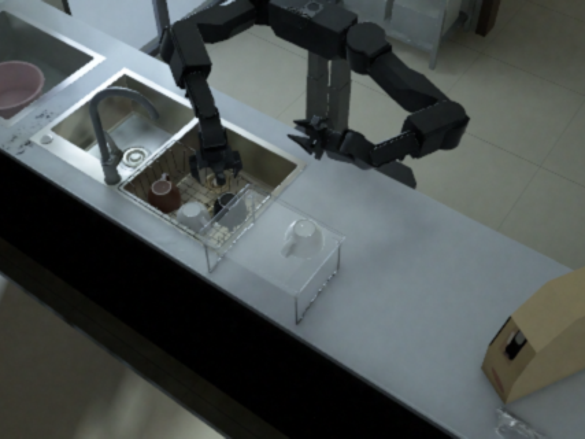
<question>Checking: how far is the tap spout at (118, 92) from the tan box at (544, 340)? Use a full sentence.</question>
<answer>The distance separating the tap spout at (118, 92) and the tan box at (544, 340) is roughly 1.21 metres.</answer>
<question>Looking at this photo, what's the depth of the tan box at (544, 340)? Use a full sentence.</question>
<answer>The camera is separated from the tan box at (544, 340) by 1.51 metres.</answer>
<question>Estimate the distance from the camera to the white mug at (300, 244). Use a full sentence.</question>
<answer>In this image, the depth of the white mug at (300, 244) is roughly 1.74 metres.</answer>
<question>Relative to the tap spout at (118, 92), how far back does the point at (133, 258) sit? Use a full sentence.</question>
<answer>Seen from the camera, the point at (133, 258) lies further off than the tap spout at (118, 92) by about 0.32 metres.</answer>
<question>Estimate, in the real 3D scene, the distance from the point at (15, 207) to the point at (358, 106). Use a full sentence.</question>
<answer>The actual distance between the point at (15, 207) and the point at (358, 106) is close to 1.75 metres.</answer>
